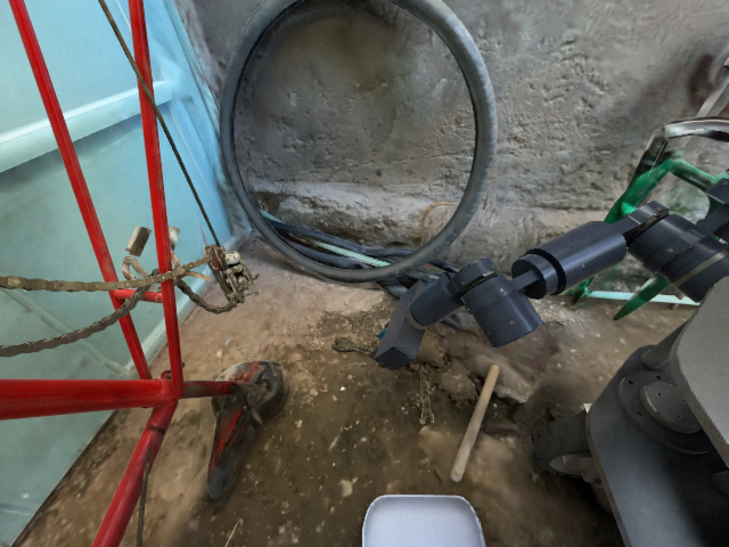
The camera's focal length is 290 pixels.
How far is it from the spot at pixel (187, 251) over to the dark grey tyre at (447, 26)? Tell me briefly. ~79.3 cm
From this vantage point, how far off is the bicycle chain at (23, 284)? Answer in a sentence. It's roughly 19.7 cm from the lens.
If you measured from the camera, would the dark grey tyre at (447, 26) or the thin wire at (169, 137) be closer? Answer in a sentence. I'd say the thin wire.
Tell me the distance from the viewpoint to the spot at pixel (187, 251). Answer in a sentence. It's 80.2 cm away.
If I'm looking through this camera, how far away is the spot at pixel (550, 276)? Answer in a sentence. Its depth is about 38.2 cm.
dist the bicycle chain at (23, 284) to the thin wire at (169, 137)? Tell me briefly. About 17.6 cm, straight-line.
